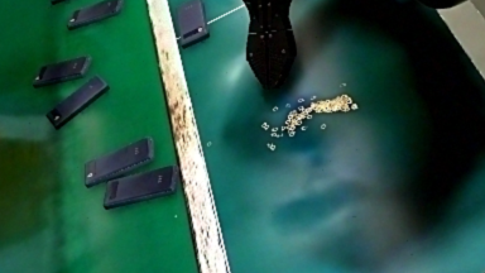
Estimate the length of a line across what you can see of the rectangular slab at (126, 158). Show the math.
True span ≈ 11.4 cm
Opposite edges: (84, 176), (153, 147)
Apparent span = √((153 - 84)² + (176 - 147)²) = 75 px
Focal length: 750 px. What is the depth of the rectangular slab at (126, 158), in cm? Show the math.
Depth = focal length · true span / apparent span = 750 · 11.4 / 75 = 114.0 cm
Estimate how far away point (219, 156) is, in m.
1.018
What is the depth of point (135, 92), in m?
1.199
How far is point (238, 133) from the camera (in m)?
1.027
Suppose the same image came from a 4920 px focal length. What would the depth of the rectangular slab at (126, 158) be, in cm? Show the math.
Depth = focal length · true span / apparent span = 4920 · 11.4 / 75 = 747.8 cm
